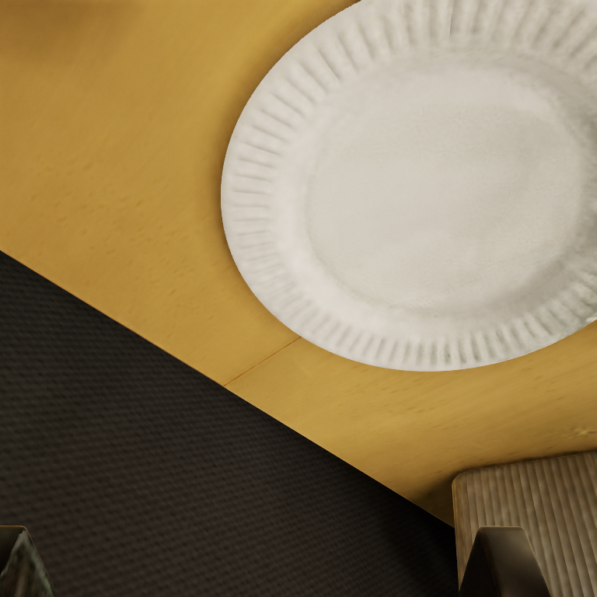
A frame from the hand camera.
Depth to the surface at <563, 413>, please.
Answer:
38.3 cm.
How far does the camera sit from the surface at <139, 301>?
Answer:
34.5 cm.
Does the surface at <392, 326> fall at a range of less than 10 cm from the camera?
Answer:
Nope.
How far is the surface at <475, 88> from me, looking through this camera?
Answer:
23.0 cm.
The surface at <585, 35> and the surface at <111, 471>: which of them is farther from the lens?
Answer:
The surface at <111, 471>.
What's the depth of the surface at <75, 277> in this frame?
Answer:
33.6 cm.
